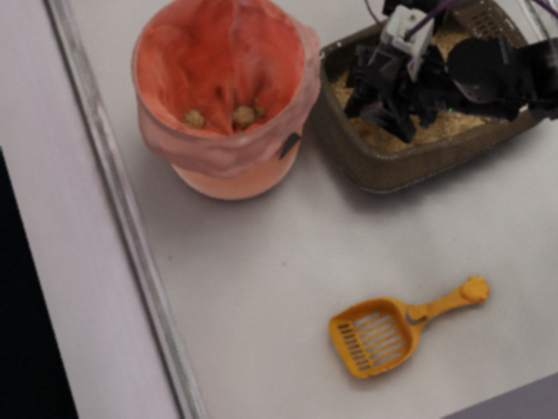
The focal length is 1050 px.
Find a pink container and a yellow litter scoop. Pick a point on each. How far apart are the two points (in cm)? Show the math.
Pink container: at (228, 21), depth ~ 151.8 cm
Yellow litter scoop: at (380, 305), depth ~ 153.6 cm
Difference across the image ~ 46.7 cm
Depth difference = 153.6 - 151.8 = 1.8 cm
Straight-line distance = sqrt(difference across the image**2 + depth difference**2) = sqrt(46.7**2 + 1.8**2) = 46.7 cm
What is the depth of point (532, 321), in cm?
154.0
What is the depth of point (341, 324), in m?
1.515
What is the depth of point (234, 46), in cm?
156.4
